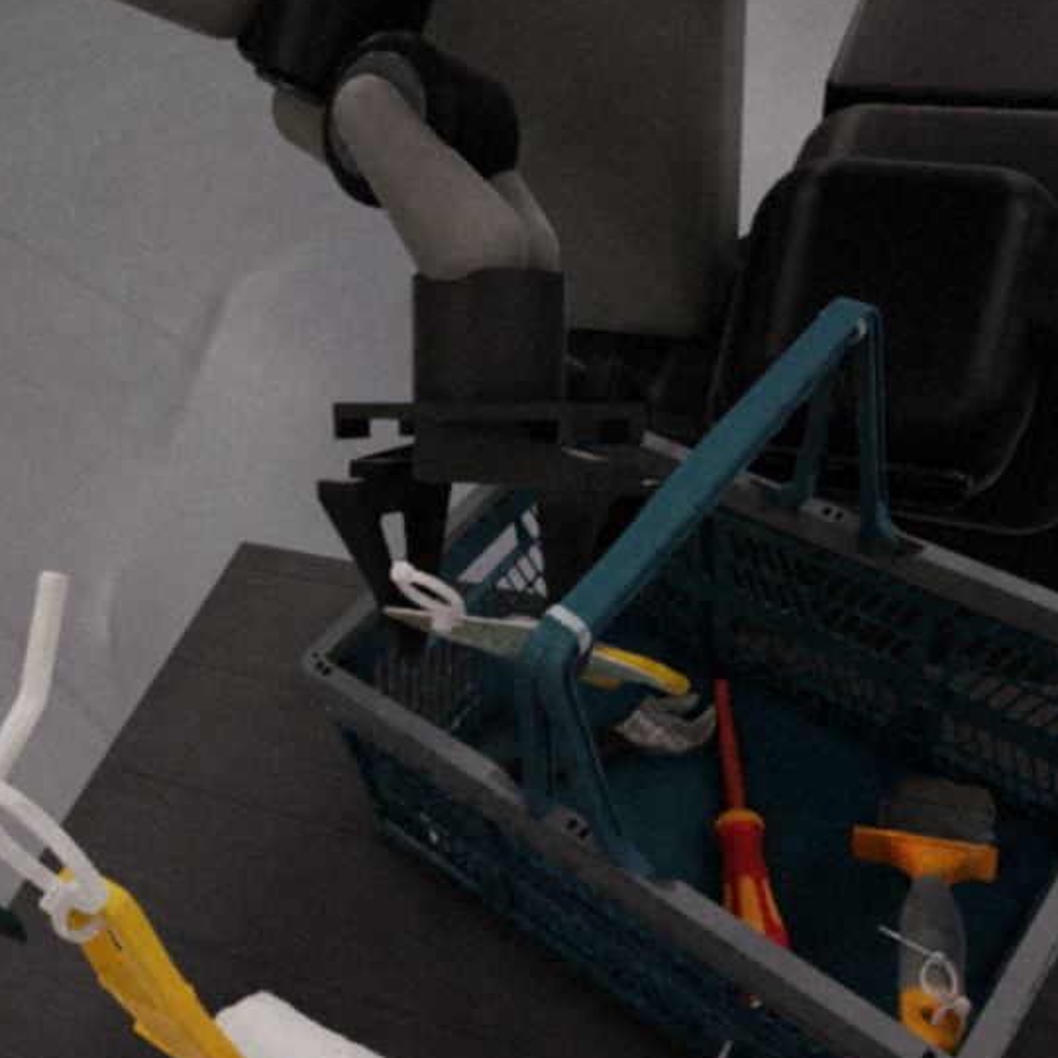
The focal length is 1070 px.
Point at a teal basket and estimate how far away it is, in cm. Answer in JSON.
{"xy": [621, 898], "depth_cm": 39.9}
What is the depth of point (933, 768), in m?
0.54
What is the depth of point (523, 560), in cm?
184.1
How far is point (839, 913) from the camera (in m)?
0.51
